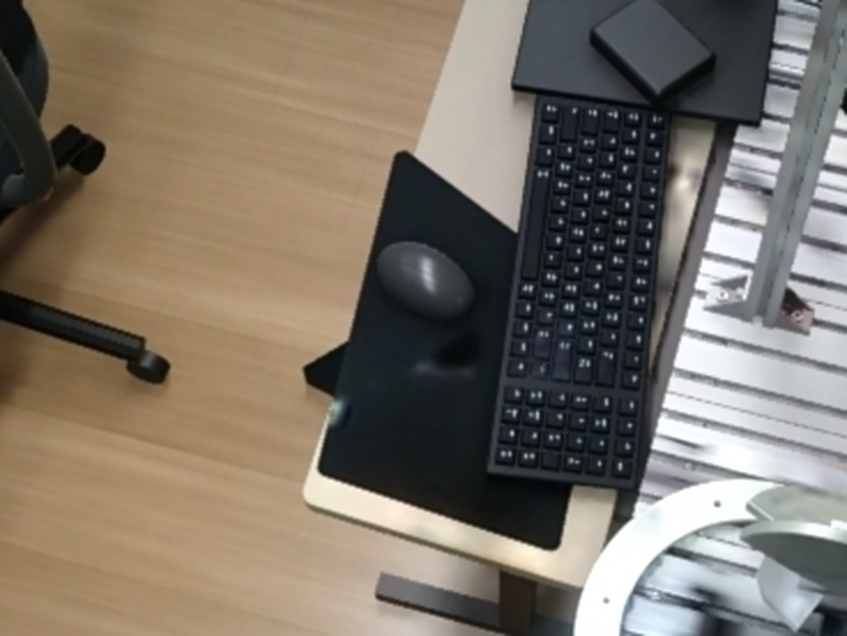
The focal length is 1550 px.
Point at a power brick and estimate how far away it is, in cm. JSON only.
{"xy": [631, 40], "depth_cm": 142.6}
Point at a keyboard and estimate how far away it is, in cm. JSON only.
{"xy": [569, 293], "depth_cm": 135.7}
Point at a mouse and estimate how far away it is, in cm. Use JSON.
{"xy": [436, 296], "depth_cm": 135.1}
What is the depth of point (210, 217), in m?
2.247
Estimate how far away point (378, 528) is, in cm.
130.6
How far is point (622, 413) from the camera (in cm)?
131.4
